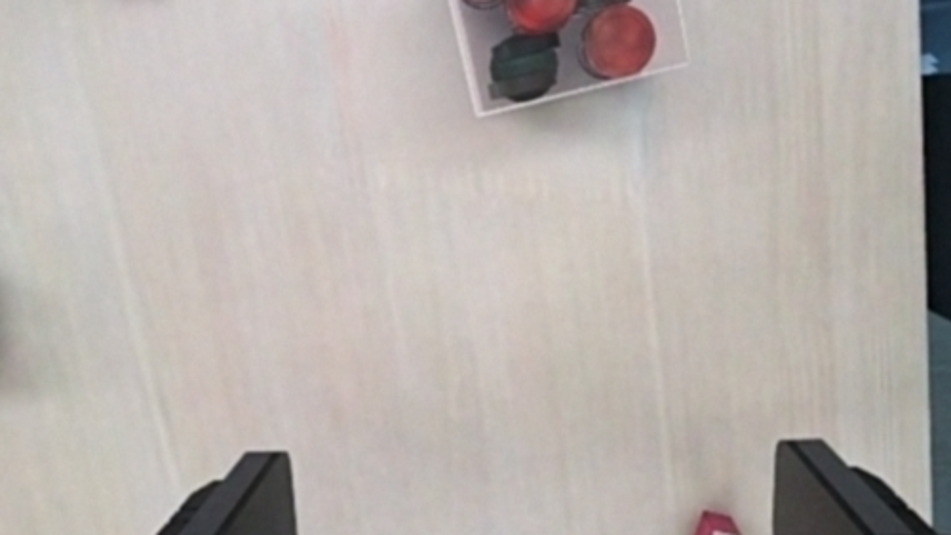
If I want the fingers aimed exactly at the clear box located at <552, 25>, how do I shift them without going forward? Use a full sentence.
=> The gripper is lined up with the clear box located at <552, 25> once it moves 0.011 m right and 0.099 m up.
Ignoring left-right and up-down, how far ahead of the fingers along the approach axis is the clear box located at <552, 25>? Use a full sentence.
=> Measured along the approach axis, the fingertips are short of the clear box located at <552, 25> by 0.183 m.
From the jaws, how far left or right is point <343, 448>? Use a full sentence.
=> To line the gripper up with point <343, 448>, it needs to move 0.100 m left.
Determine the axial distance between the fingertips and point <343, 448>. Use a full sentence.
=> In the pointing direction, the distance still to close between the jaws and point <343, 448> is 0.301 m.
